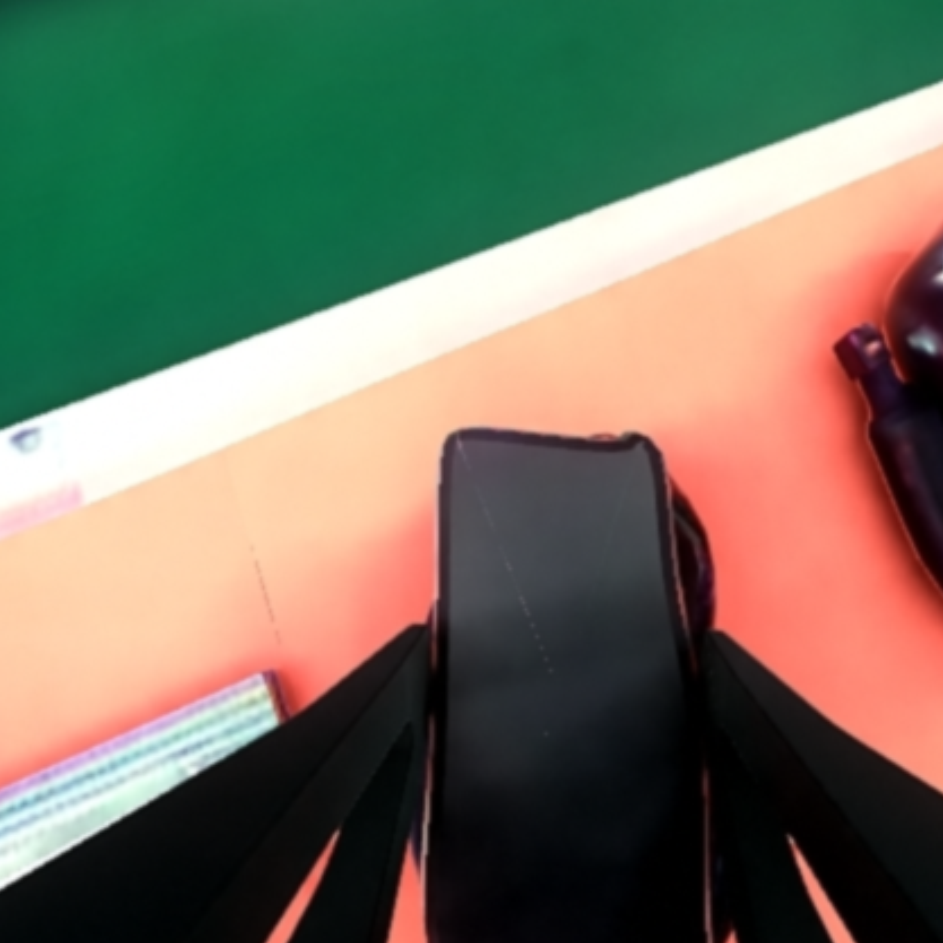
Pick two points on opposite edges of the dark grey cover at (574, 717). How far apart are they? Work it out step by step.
Real span ≈ 4.1 cm
Edge pixels: (429, 717), (700, 717)
Span in the image = 700 − 429 = 271 px
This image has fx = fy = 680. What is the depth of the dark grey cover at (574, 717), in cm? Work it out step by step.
Distance = focal length × real span ÷ span in the image = 680 × 4.1 ÷ 271 = 10.3 cm
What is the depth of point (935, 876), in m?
0.050
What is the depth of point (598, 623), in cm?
10.5
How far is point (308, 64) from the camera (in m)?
0.232
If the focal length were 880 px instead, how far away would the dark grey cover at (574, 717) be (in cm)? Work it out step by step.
Distance = focal length × real span ÷ span in the image = 880 × 4.1 ÷ 271 = 13.3 cm
